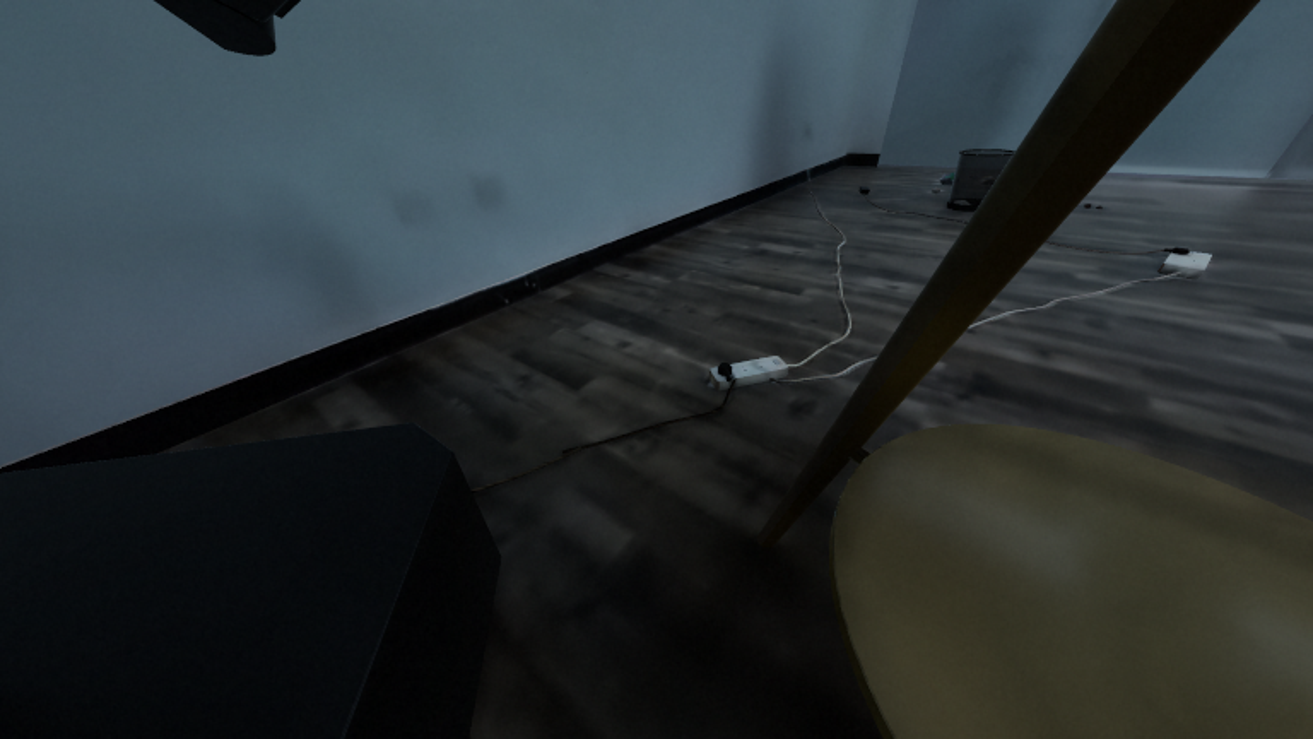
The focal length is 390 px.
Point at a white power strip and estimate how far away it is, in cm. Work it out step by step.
Pixel: (751, 373)
Endpoints: (709, 380), (786, 365)
Size in the image = √((786 - 709)² + (380 - 365)²) = 78 px
Actual size ≈ 18.6 cm
Depth = focal length × actual size / size in the image = 390 × 18.6 / 78 = 93.0 cm
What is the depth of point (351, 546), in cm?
33.8
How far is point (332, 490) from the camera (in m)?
0.39
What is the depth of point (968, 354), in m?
0.98
